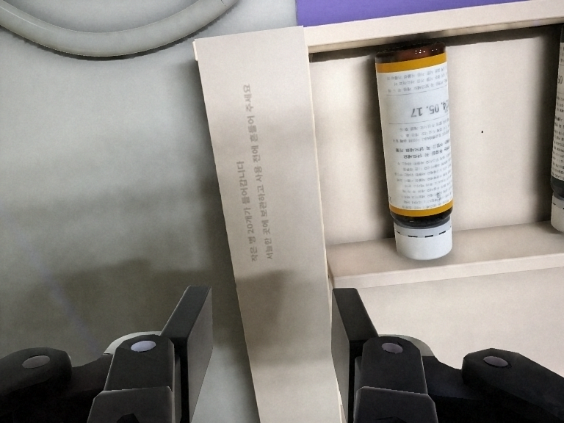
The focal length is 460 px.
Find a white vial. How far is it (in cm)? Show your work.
Location: (411, 154)
Endpoints: (409, 44), (422, 237)
Size in the image = √((422 - 409)² + (237 - 44)²) = 193 px
Real size ≈ 6.9 cm
Depth = focal length · real size / size in the image = 460 · 6.9 / 193 = 16.4 cm
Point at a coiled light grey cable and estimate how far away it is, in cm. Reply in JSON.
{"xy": [182, 20], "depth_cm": 16.1}
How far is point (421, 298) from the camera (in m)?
0.210
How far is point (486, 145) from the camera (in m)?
0.186
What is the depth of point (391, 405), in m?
0.067
